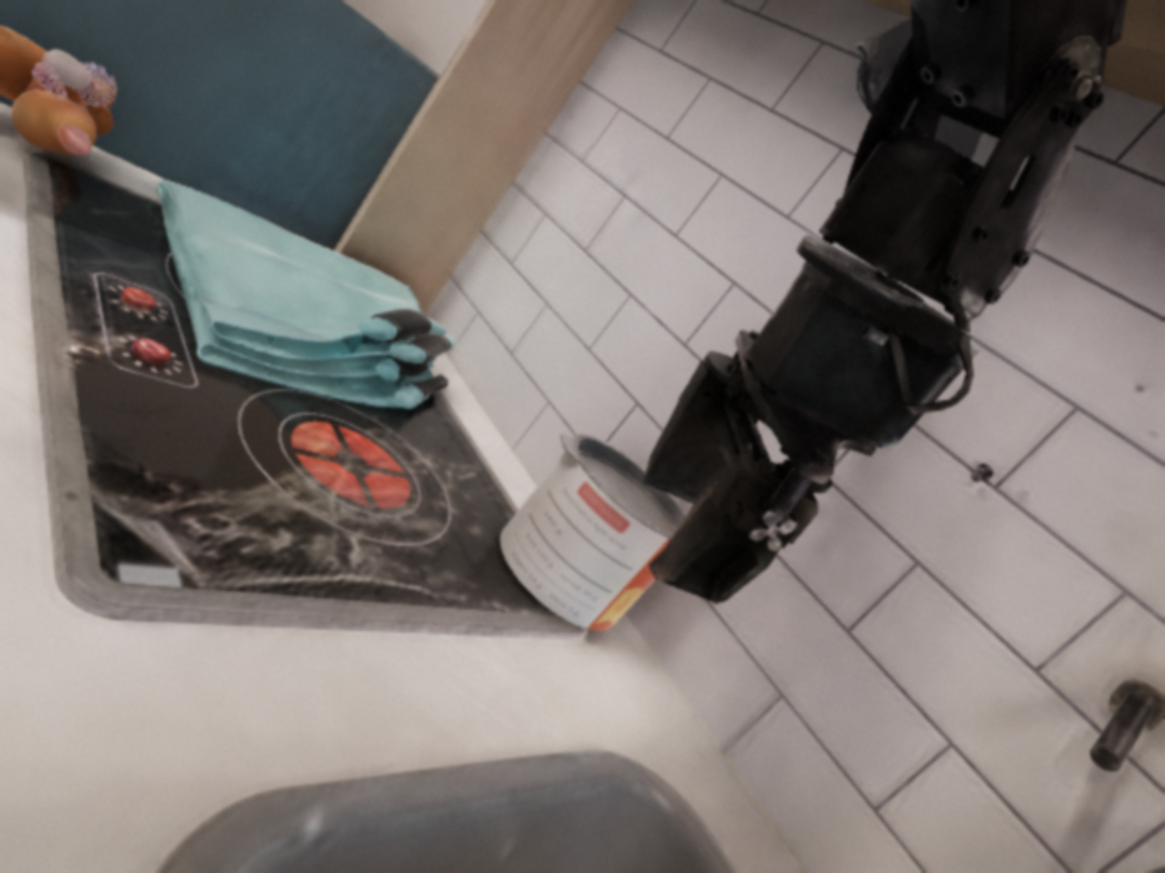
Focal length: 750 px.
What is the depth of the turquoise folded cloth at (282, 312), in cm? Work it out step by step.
Real size ≈ 13.6 cm
Opposite edges: (175, 264), (445, 386)
Size in the image = sqrt((445 - 175)^2 + (386 - 264)^2) = 296 px
Distance from the camera = focal length * real size / size in the image = 750 * 13.6 / 296 = 34.5 cm
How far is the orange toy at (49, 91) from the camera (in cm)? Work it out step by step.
Real size ≈ 4.4 cm
Opposite edges: (29, 143), (66, 52)
Size in the image = sqrt((66 - 29)^2 + (143 - 52)^2) = 98 px
Distance from the camera = focal length * real size / size in the image = 750 * 4.4 / 98 = 33.7 cm
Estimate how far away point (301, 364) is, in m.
0.322
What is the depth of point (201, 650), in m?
0.186
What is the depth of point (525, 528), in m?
0.306
